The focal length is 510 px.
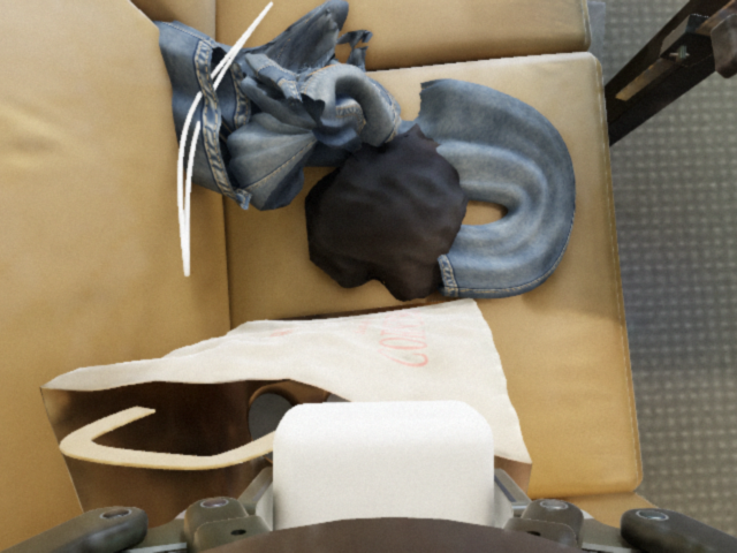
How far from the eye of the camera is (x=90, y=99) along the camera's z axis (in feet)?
1.351

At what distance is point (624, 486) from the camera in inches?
24.76

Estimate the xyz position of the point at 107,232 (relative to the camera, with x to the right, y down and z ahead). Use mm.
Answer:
(-208, -35, 410)

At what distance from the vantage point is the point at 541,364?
62.9 centimetres

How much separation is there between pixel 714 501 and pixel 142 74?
1.268 m

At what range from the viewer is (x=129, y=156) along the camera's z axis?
1.450ft

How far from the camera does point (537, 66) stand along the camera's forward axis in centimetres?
67.0

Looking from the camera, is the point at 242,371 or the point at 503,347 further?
the point at 503,347

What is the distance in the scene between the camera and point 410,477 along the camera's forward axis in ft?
0.428

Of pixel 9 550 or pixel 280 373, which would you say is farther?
pixel 280 373

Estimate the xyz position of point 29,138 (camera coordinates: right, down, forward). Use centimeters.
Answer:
(-23.7, -9.6, 36.1)

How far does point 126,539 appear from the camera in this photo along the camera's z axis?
0.323 feet

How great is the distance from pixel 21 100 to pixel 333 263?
0.338m

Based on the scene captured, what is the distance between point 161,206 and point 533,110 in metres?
0.435

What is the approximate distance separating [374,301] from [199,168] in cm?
26.1

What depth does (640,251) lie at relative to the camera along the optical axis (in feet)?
3.545

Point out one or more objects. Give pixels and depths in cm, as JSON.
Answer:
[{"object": "dark cloth", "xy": [410, 221], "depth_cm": 56.3}, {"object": "white cord", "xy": [185, 240], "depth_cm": 41.5}, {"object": "blue jeans", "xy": [297, 93], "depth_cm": 52.1}]
